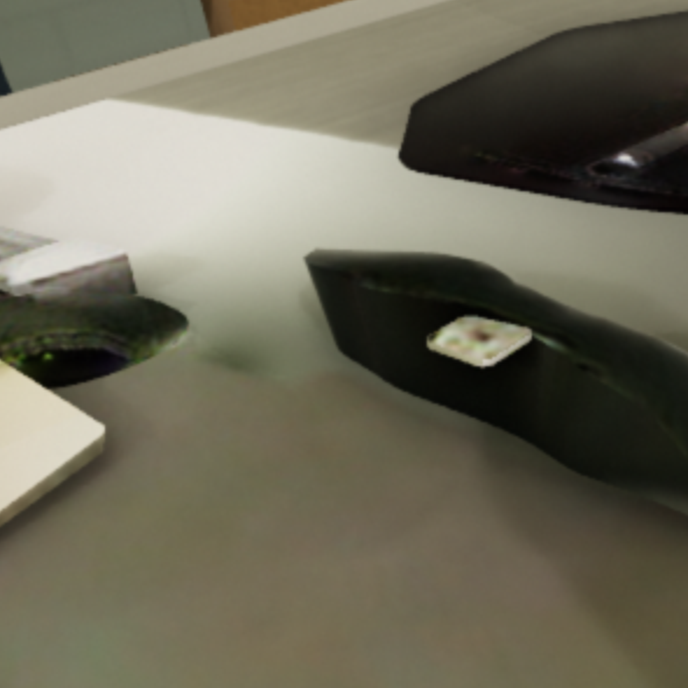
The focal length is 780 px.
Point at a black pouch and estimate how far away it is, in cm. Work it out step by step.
Position in the image: (451, 309)
Endpoints: (510, 433), (566, 303)
Span in the image = √((566 - 510)² + (433 - 303)²) = 142 px
Real span ≈ 3.2 cm
Distance = focal length × real span / span in the image = 780 × 3.2 / 142 = 17.6 cm
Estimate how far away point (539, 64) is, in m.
0.35
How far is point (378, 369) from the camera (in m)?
0.20
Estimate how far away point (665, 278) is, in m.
0.21
